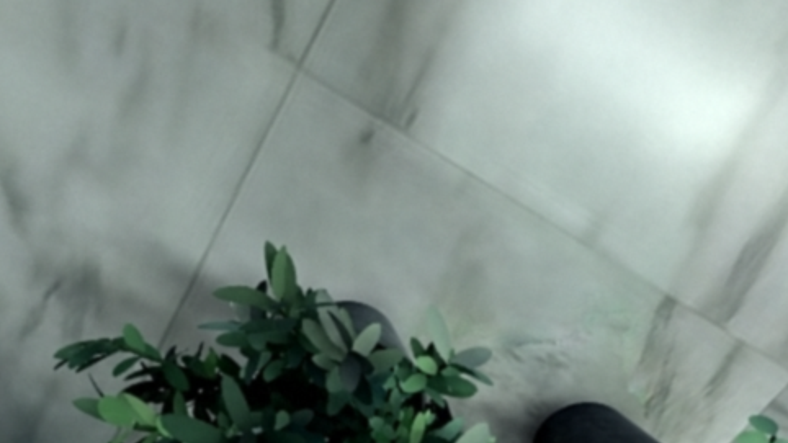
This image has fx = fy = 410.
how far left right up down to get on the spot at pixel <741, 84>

17.8cm to the right and 12.9cm up.

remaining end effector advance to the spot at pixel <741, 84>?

6.2cm.

